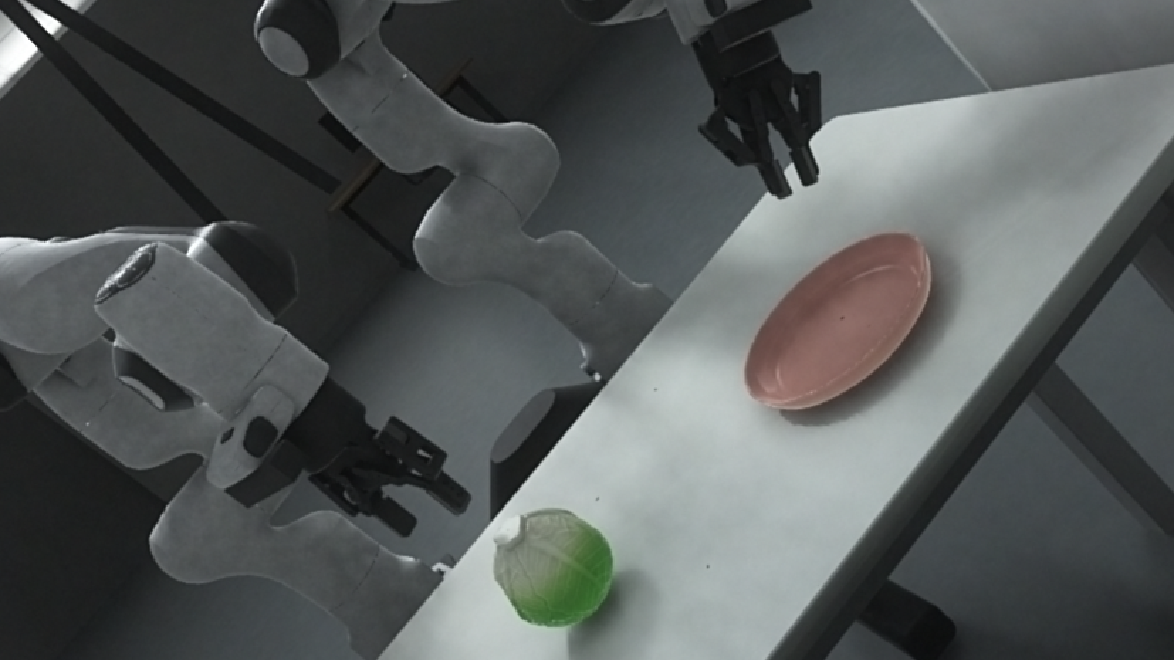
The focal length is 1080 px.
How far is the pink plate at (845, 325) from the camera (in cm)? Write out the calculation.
Real size ≈ 19.7 cm
Edge pixels: (761, 401), (920, 242)
Size in pixels = √((920 − 761)² + (401 − 242)²) = 225 px
Distance from the camera = focal length × real size ÷ size in pixels = 1080 × 19.7 ÷ 225 = 94.6 cm
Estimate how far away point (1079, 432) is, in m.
1.445
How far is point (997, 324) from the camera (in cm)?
82.6
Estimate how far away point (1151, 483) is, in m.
1.491
